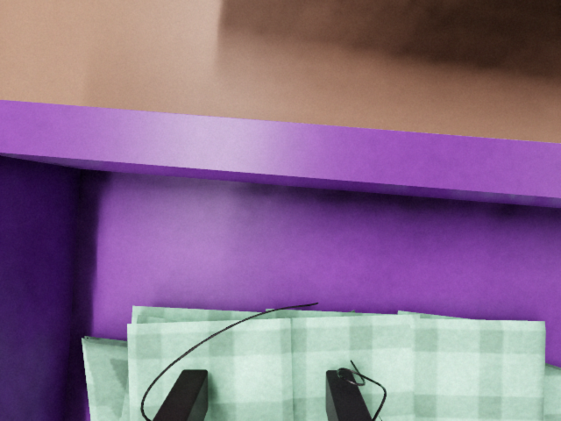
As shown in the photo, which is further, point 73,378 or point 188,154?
point 73,378

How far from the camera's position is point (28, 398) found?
0.160 meters

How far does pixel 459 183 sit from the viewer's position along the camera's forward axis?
115 millimetres

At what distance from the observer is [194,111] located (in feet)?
0.616

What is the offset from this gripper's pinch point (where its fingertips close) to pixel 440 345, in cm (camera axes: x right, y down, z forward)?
(10.5, -1.8, 0.7)

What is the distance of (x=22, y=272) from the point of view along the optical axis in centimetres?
15.0

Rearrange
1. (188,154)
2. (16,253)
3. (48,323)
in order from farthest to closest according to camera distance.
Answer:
(48,323) → (16,253) → (188,154)

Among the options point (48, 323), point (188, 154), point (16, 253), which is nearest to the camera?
point (188, 154)

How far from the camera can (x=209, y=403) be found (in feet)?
0.519

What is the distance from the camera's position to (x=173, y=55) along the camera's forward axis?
187 mm

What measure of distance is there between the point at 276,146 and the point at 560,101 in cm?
20.0

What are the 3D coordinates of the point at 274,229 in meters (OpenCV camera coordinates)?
(-0.004, 0.012, 0.184)

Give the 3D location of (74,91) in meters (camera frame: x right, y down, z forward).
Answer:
(-0.138, -0.079, 0.189)

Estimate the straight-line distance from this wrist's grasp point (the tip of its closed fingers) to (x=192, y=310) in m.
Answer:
0.061

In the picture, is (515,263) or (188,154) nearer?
(188,154)

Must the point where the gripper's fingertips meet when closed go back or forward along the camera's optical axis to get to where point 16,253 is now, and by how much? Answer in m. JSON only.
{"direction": "back", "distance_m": 0.019}

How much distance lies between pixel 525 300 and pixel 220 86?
24.2 cm

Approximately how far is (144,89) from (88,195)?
7.9 cm

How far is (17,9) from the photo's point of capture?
18.8 cm

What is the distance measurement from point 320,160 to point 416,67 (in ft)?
0.405

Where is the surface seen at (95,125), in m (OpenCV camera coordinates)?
(-0.077, -0.035, 0.117)

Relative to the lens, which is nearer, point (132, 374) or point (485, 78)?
point (132, 374)

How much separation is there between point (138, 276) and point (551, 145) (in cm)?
22.7

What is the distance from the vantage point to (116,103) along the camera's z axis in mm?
189

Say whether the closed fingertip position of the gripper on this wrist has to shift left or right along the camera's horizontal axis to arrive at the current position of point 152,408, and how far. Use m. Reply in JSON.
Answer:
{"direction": "left", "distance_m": 0.064}

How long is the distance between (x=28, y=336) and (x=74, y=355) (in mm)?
42

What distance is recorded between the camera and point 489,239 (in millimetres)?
182
